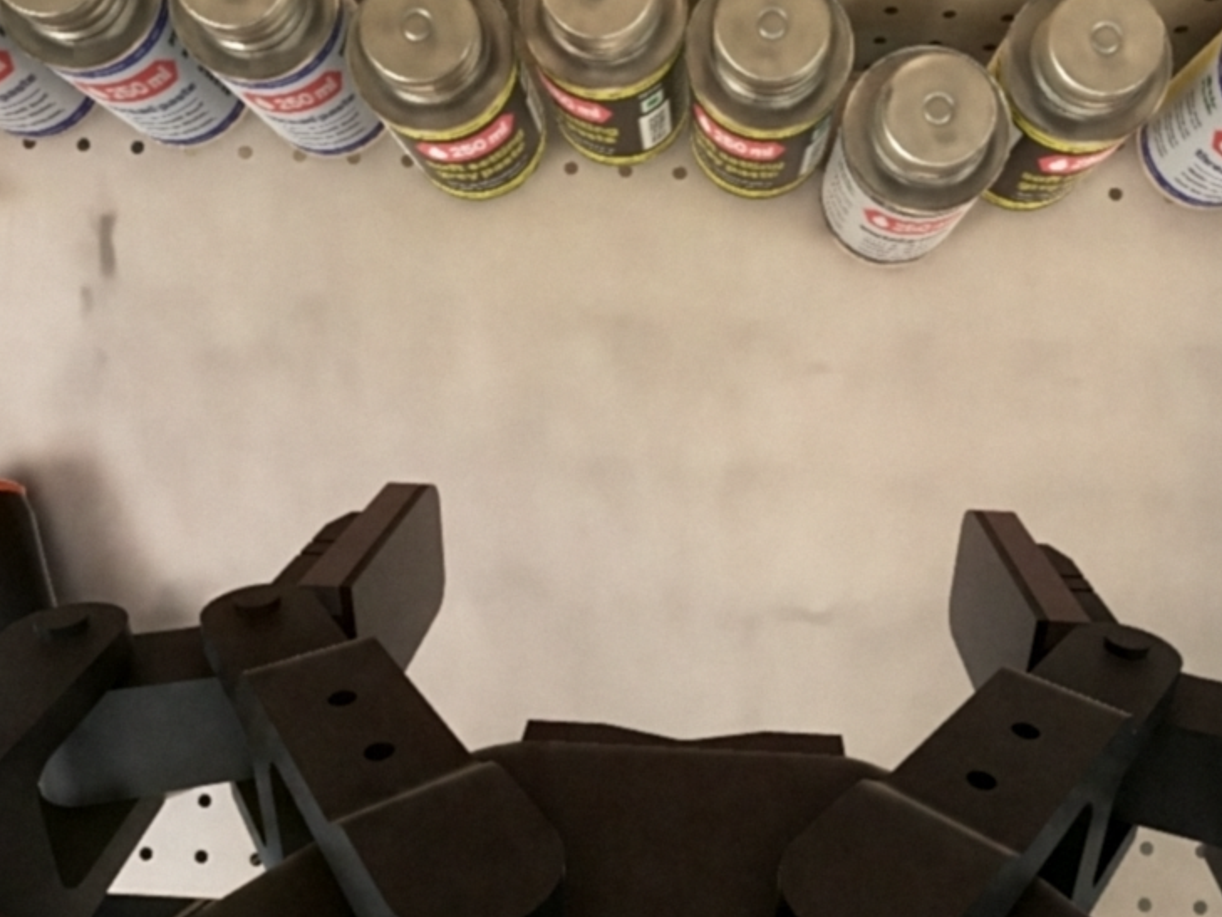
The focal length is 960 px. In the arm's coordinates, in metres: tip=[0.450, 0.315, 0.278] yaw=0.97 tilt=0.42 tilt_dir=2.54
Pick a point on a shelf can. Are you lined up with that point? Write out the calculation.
Shelf can: at (446, 76)
Where the gripper would land: (704, 529)
Gap right in the image ~ -0.103 m
Gap up in the image ~ 0.164 m
Image right, in the arm's axes = (cos(yaw), sin(yaw)) = (cos(0.97), sin(0.97)) = (0.565, 0.825)
Image up, in the arm's axes = (-sin(yaw), cos(yaw)) = (-0.825, 0.565)
Move = gap right * image right + gap up * image up = -0.103 * (0.565, 0.825) + 0.164 * (-0.825, 0.565) = (-0.193, 0.008) m
New position = tip + move = (0.450, 0.315) + (-0.193, 0.008) = (0.257, 0.323) m
Length of the move = sqrt((-0.193)**2 + 0.008**2) = 0.193 m
Lined up (within 0.02 m)? 0.193 >= 0.02, so no
